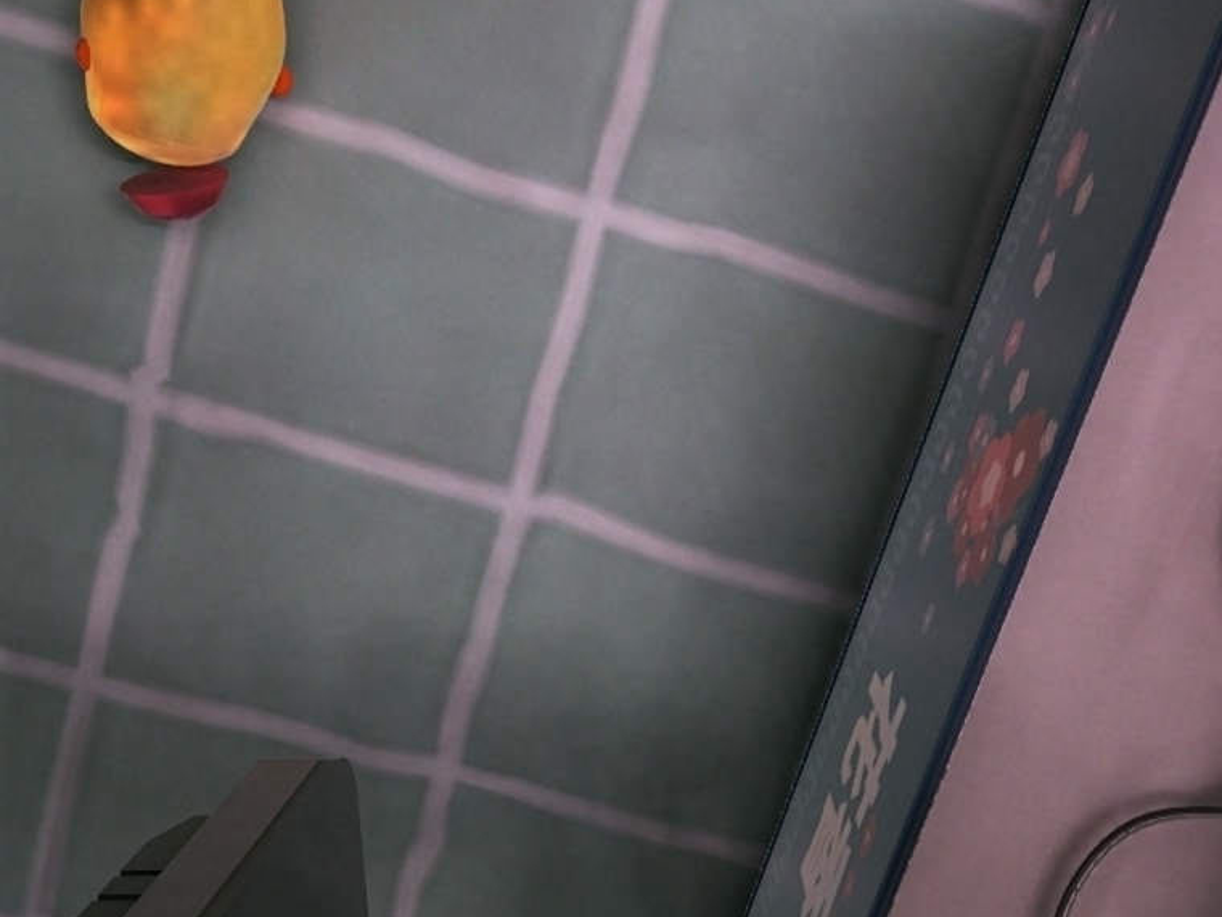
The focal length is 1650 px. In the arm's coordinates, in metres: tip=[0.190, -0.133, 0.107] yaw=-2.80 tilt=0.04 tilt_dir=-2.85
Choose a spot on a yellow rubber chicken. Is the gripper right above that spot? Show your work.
Yellow rubber chicken: at (151, 34)
Spot straight below the gripper: (815, 598)
Gap right in the picture ~ -0.073 m
Gap up in the picture ~ 0.072 m
Picture right, in the arm's axes = (cos(yaw), sin(yaw)) = (cos(-2.80), sin(-2.80)) = (-0.942, -0.335)
Picture up, in the arm's axes = (-sin(yaw), cos(yaw)) = (0.335, -0.942)
Move = gap right * picture right + gap up * picture up = -0.073 * (-0.942, -0.335) + 0.072 * (0.335, -0.942) = (0.093, -0.043) m
Target = tip + move = (0.190, -0.133) + (0.093, -0.043) = (0.283, -0.176) m
Distance to move = sqrt(0.093**2 + (-0.043)**2) = 0.102 m
Lined up (within 0.02 m)? 0.102 >= 0.02, so no
